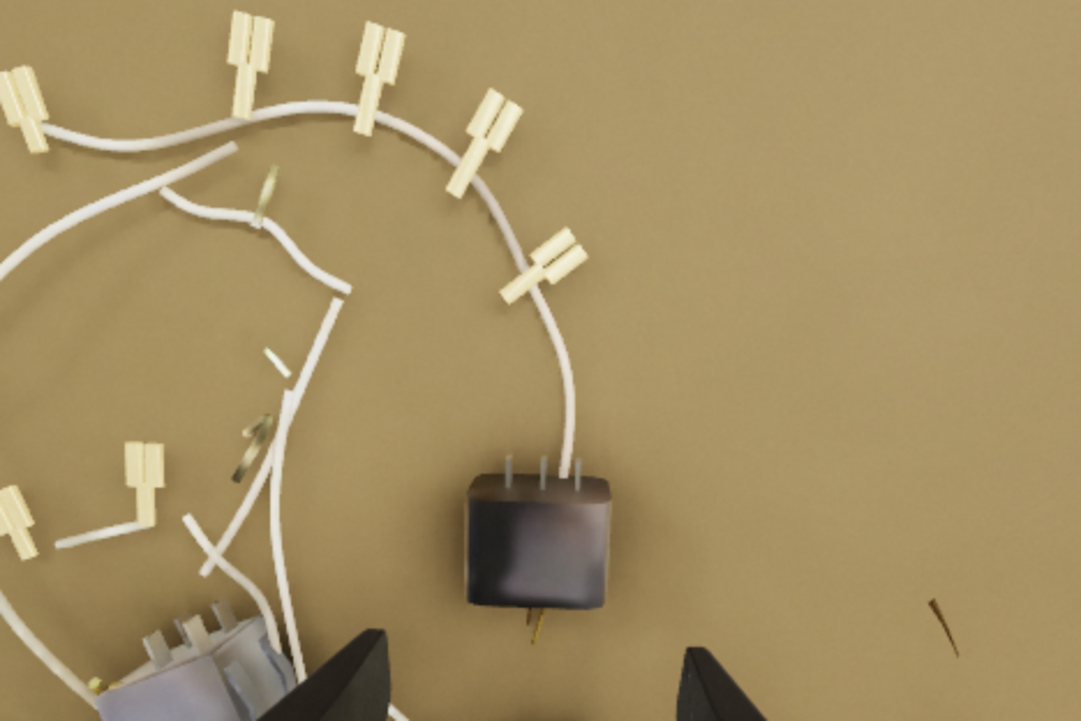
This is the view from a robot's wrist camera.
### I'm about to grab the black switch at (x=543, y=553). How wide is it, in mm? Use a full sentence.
The black switch at (x=543, y=553) has a width of 28 millimetres.

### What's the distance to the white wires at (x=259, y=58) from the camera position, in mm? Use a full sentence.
In this image, the depth of the white wires at (x=259, y=58) is roughly 131 millimetres.

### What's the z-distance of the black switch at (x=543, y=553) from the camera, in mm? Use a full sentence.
The depth of the black switch at (x=543, y=553) is 133 millimetres.

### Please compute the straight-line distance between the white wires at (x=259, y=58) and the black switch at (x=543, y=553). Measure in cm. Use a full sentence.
The estimated distance from the black switch at (x=543, y=553) to the white wires at (x=259, y=58) is 10.7 centimetres.

